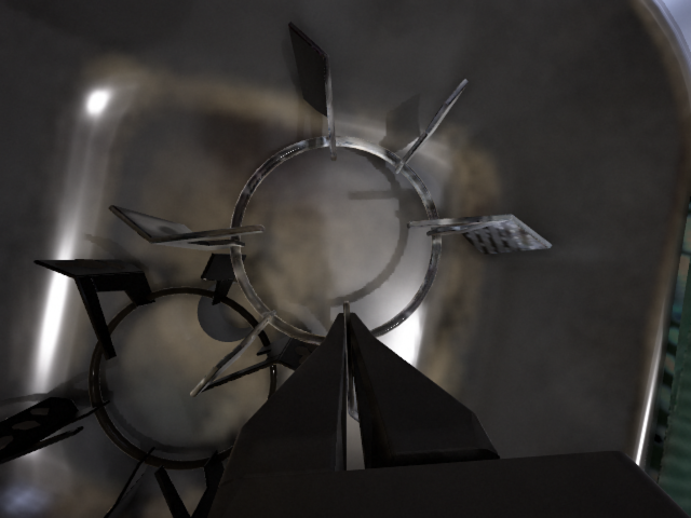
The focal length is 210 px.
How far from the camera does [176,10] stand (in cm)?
12.7

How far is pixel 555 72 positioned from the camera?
109 mm

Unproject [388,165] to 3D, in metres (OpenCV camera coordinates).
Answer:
(0.038, -0.083, 0.182)

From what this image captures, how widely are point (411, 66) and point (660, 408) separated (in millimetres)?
206

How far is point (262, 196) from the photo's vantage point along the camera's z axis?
7.13 inches

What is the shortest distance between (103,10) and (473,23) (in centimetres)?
22.7

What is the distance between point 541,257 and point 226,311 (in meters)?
0.266

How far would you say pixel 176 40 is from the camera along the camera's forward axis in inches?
5.74

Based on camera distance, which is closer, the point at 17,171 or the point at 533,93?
the point at 533,93

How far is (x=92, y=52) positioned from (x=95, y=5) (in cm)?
3.3

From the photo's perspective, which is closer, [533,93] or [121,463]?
[533,93]

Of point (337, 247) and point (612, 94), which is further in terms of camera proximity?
point (337, 247)

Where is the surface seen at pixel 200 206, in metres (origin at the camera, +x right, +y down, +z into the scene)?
(-0.128, -0.046, 0.181)

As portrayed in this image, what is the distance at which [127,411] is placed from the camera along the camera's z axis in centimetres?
17.9

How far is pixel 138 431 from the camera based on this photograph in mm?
179

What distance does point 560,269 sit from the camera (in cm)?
11.6

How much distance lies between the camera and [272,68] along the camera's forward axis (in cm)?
15.2
